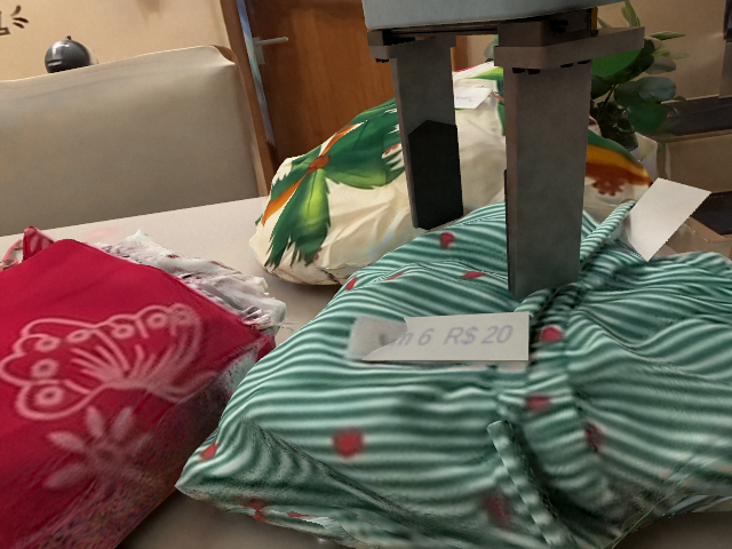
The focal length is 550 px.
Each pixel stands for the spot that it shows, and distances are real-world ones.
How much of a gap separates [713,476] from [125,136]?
768mm

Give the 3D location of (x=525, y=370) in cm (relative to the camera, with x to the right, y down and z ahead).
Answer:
(5.6, 3.3, 19.2)

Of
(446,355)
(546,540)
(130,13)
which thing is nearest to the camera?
(546,540)

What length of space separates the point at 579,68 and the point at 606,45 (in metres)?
0.021

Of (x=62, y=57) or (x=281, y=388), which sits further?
(x=62, y=57)

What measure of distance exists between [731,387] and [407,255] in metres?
0.170

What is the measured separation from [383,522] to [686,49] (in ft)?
6.512

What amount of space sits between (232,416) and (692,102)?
6.647 ft

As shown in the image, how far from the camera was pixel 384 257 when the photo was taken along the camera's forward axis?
1.035 ft

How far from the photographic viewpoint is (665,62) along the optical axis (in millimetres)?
1420

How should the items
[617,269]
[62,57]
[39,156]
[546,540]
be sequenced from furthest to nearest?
[62,57] → [39,156] → [617,269] → [546,540]

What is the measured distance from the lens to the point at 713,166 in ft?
5.296

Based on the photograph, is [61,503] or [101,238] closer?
[61,503]

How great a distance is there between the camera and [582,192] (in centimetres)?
20.7

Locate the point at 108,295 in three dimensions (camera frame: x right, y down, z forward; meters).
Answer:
(-0.123, 0.010, 0.261)

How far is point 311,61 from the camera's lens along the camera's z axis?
78.74 inches

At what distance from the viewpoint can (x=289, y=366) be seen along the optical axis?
20.9 cm

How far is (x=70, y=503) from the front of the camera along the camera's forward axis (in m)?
0.197

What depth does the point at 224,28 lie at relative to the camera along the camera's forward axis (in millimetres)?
1797

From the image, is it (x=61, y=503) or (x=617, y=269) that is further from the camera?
(x=617, y=269)

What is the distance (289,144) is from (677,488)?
2.076 meters

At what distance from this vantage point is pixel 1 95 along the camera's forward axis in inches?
29.01

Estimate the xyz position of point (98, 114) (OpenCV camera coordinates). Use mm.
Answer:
(-362, -216, 742)
